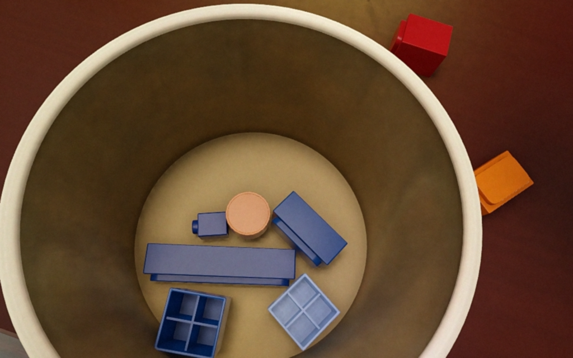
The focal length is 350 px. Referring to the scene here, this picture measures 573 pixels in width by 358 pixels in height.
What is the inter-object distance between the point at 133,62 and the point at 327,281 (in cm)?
17.7

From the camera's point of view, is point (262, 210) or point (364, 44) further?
point (262, 210)

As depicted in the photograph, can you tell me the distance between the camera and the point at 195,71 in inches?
7.27

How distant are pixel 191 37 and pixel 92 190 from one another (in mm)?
90

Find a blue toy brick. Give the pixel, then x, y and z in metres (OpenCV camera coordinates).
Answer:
(188, 330), at (-0.061, 0.095, 0.221)

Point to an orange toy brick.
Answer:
[501,169]

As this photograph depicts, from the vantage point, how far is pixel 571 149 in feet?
1.001

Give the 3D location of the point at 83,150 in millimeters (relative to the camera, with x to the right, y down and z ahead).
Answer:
(-92, -13, 160)

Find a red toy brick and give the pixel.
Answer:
(411, 37)

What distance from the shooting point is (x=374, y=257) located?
9.13 inches

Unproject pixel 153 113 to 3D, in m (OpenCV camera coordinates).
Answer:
(-0.074, -0.036, 0.195)

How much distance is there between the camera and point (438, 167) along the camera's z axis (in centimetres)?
15.3

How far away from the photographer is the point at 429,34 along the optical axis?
0.958 feet

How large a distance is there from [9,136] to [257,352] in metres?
0.247

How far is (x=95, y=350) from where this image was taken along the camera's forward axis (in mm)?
134

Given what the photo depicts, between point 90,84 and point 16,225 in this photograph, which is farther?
point 90,84

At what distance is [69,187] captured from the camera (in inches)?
6.16

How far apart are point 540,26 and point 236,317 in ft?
1.265

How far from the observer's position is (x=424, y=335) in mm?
128

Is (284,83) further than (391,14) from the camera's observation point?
No
